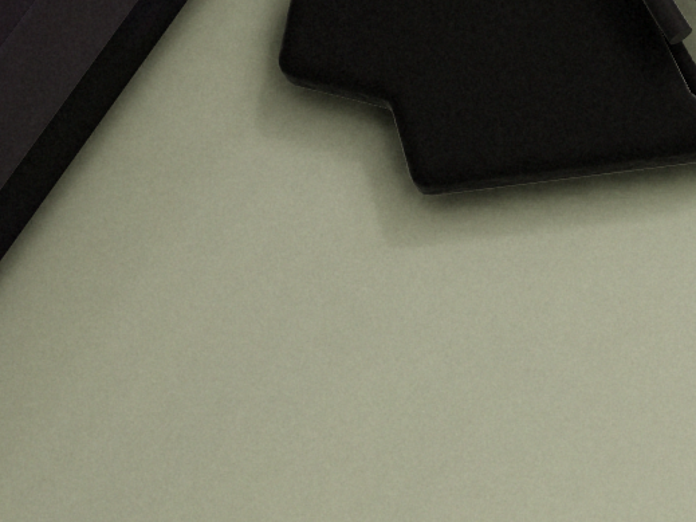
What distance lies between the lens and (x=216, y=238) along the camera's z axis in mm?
399

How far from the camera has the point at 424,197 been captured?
1.283 feet

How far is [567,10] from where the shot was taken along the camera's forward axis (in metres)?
0.383

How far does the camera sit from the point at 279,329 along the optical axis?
38.9 cm

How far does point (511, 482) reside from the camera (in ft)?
1.203

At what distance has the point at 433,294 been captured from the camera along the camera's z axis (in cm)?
38.3

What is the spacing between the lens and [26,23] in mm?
361

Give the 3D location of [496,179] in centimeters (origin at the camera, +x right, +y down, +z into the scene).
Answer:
(3.3, -1.8, 37.8)

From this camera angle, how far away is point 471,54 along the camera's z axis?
38.4 centimetres

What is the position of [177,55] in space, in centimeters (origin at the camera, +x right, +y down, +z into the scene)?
(-4.1, -5.0, 41.6)

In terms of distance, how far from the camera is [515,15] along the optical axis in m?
0.385
